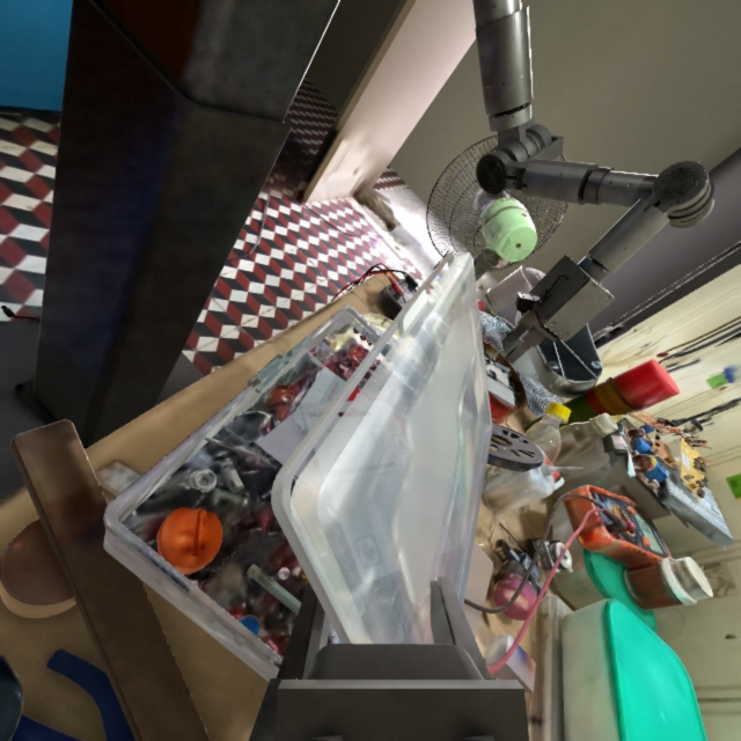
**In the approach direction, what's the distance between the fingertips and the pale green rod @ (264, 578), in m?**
About 0.052m.

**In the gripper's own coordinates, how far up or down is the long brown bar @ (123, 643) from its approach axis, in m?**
You'd move 0.067m down.

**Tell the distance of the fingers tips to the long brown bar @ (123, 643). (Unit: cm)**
About 15.7cm straight-line.

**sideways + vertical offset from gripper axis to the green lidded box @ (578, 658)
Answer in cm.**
Move the gripper 20.5cm right and 23.5cm down.

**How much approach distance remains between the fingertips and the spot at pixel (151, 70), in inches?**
That'd be 9.2in.

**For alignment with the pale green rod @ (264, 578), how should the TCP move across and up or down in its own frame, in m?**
Go 0.056m left and 0.029m down.

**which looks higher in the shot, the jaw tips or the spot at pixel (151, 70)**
In the shot, the spot at pixel (151, 70) appears higher than the jaw tips.

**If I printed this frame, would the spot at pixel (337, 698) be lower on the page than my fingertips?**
Yes.

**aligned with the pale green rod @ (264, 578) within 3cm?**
No

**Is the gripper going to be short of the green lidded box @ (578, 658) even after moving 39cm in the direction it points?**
No

